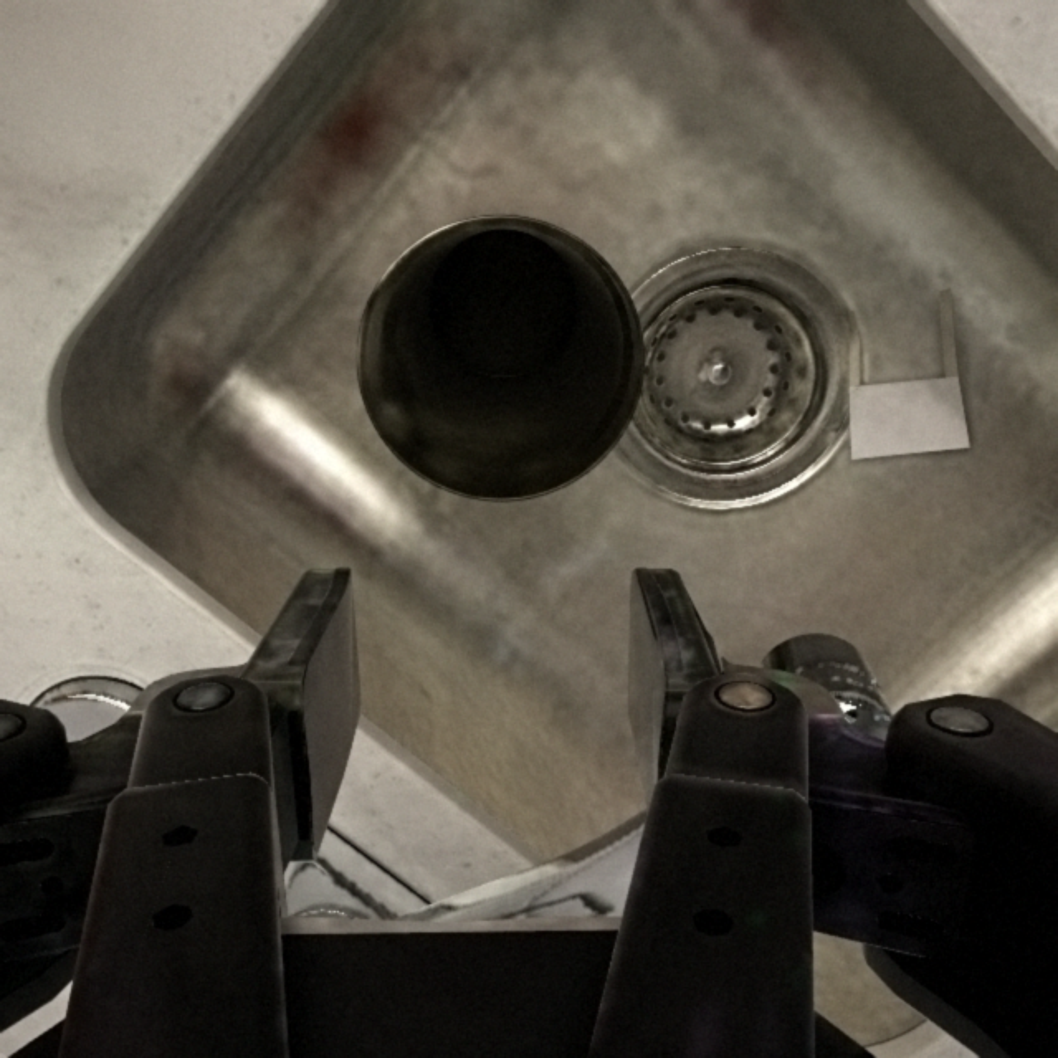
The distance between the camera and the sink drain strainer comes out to 495 mm.
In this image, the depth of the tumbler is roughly 449 mm.
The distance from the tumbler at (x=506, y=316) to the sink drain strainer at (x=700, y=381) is 102 mm.
